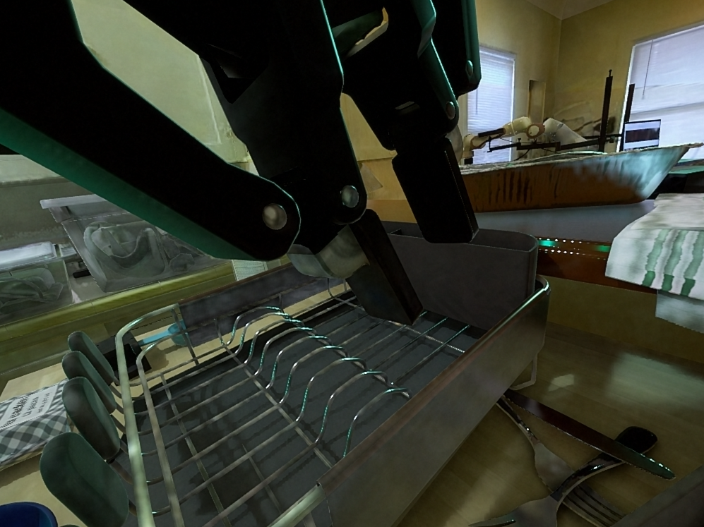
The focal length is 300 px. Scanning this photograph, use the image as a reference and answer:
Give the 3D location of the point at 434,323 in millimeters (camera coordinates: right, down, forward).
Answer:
(122, 89, 425)

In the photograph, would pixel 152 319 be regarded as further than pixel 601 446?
Yes

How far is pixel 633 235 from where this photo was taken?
25.5 centimetres

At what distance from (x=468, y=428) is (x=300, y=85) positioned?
233mm

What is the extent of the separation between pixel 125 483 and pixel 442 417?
0.937 ft

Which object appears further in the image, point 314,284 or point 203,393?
point 314,284

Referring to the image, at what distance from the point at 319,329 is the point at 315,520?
0.872ft

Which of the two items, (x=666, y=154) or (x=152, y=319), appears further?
(x=152, y=319)

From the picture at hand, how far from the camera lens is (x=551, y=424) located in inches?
9.98

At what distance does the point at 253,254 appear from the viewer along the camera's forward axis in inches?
2.14

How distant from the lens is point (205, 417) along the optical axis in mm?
326

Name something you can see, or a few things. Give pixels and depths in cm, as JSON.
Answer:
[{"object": "grey dish rack", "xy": [337, 418], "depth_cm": 29.3}, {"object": "foil tray", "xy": [541, 192], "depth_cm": 42.1}]

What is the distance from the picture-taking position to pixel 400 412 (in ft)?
0.516

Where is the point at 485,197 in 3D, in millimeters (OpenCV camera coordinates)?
(206, -99, 451)

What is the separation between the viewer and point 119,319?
0.891 m

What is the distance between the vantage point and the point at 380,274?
8.1 centimetres

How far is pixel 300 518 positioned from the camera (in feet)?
0.395

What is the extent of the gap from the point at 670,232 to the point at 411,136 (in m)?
0.286
